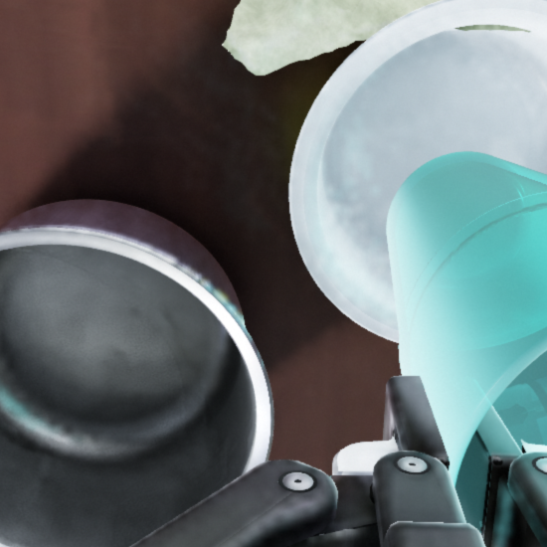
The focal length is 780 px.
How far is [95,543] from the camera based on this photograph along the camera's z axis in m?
0.332

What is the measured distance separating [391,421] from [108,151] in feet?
0.727

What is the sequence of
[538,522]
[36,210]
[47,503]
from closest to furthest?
1. [538,522]
2. [36,210]
3. [47,503]

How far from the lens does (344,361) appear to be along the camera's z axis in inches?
15.00

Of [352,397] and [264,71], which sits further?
[352,397]

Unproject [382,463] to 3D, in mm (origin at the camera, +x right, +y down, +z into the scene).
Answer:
(17, 30, 123)

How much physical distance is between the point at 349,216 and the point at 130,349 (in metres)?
0.121

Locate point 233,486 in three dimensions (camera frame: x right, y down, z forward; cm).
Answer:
(-0.6, 3.1, 11.5)

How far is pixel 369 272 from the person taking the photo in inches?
12.93

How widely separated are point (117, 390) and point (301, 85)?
0.168m

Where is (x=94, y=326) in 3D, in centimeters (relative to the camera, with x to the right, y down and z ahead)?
(-8.3, 2.5, 36.5)

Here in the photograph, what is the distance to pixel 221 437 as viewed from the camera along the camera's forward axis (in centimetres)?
35.1

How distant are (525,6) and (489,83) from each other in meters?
0.065

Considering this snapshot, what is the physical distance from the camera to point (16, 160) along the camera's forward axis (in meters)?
0.337

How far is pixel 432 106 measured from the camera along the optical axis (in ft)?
1.088

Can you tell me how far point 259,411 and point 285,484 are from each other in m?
0.183

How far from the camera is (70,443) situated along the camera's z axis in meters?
0.382

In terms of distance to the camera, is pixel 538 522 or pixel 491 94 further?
pixel 491 94

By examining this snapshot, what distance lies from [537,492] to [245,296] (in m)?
0.258

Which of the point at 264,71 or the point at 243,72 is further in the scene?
the point at 243,72

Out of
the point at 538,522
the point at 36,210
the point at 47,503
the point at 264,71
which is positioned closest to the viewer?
the point at 538,522

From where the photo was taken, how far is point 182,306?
0.363 meters

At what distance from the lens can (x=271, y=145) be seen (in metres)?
0.339
